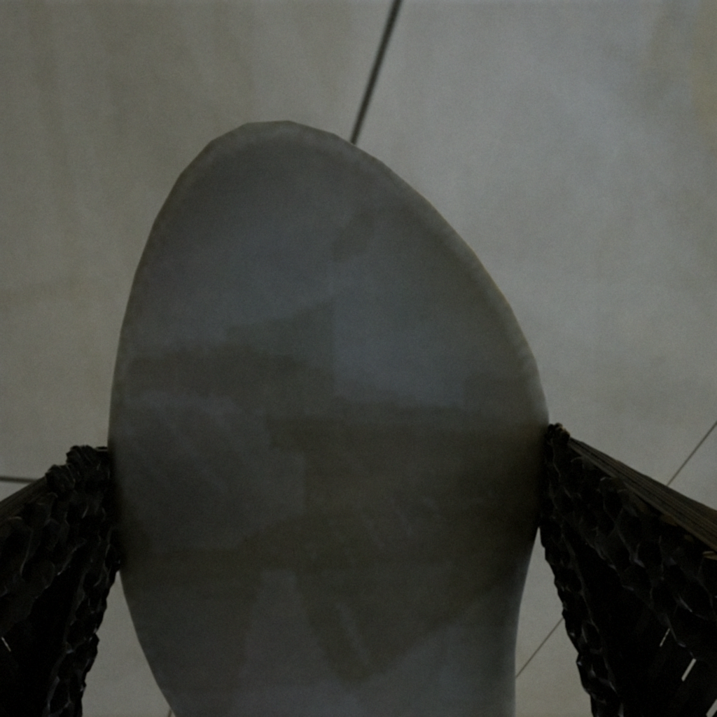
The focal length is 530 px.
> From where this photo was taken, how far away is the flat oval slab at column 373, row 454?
about 95 mm
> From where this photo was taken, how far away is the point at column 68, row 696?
about 79 mm
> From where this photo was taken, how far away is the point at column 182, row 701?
about 104 mm
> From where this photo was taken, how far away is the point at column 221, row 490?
about 95 mm
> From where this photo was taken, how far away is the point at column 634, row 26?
about 212 mm
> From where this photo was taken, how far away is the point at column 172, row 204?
about 84 mm
